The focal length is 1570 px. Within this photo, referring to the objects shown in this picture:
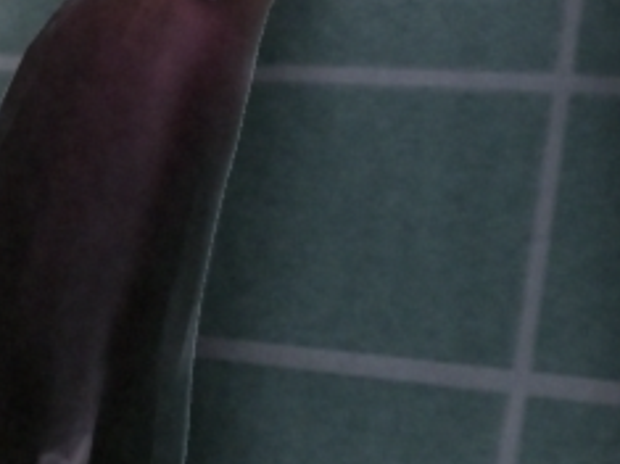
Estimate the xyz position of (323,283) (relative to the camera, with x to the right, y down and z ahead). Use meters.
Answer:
(0.002, 0.007, 0.211)

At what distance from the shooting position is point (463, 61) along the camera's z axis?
21.2 centimetres

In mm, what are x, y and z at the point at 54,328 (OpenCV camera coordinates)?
(-29, 11, 180)

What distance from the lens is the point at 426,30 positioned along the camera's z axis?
0.708 feet

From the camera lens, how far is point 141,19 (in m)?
0.196

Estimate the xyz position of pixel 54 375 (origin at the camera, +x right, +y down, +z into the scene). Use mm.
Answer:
(-29, 16, 179)

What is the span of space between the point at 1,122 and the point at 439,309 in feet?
0.198

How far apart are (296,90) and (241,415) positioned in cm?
4.6

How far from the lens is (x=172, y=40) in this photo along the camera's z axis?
19.5cm

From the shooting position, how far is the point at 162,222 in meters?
0.190

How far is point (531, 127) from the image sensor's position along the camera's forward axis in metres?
0.206

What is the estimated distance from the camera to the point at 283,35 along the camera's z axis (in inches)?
8.80

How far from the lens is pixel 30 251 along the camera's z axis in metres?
0.184

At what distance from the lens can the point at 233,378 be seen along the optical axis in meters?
0.212
